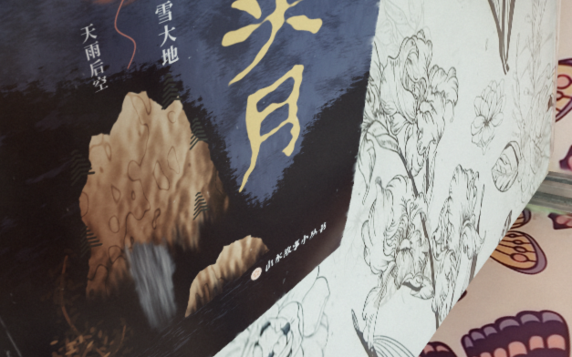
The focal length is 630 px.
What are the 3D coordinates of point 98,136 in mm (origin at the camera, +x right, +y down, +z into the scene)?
(-47, -11, 156)

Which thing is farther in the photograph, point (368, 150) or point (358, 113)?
point (368, 150)

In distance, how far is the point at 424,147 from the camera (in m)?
0.411

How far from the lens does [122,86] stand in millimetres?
154

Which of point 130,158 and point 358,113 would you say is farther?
point 358,113

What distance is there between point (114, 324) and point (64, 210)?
5.1 centimetres

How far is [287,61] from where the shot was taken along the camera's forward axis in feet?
0.637

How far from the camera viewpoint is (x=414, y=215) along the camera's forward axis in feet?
1.371

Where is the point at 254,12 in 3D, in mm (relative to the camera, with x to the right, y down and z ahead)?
(-9, -46, 174)

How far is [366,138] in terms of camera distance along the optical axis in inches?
13.81

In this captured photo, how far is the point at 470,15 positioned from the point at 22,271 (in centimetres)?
35.6

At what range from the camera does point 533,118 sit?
57.8 centimetres

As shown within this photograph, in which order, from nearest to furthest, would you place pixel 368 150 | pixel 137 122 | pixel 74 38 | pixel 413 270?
pixel 74 38 < pixel 137 122 < pixel 368 150 < pixel 413 270

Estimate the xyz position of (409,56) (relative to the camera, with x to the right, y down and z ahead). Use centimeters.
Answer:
(7.2, -7.2, 37.2)

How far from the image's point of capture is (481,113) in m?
0.475

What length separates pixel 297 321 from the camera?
0.330 meters

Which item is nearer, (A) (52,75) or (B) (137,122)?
(A) (52,75)

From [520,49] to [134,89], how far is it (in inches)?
17.06

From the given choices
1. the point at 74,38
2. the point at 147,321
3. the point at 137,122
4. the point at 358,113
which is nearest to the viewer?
the point at 74,38

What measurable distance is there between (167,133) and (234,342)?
148 mm

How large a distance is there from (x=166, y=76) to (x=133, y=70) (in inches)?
0.43

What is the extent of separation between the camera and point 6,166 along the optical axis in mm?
141
